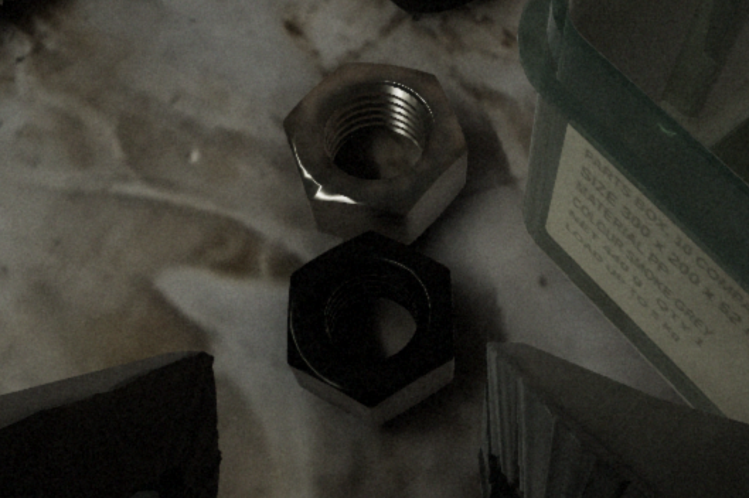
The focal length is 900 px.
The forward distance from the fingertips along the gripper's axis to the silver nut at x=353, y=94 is 4 cm.
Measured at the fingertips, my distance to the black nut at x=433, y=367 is 2 cm.
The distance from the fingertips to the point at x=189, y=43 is 8 cm.
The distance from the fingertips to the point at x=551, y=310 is 4 cm.
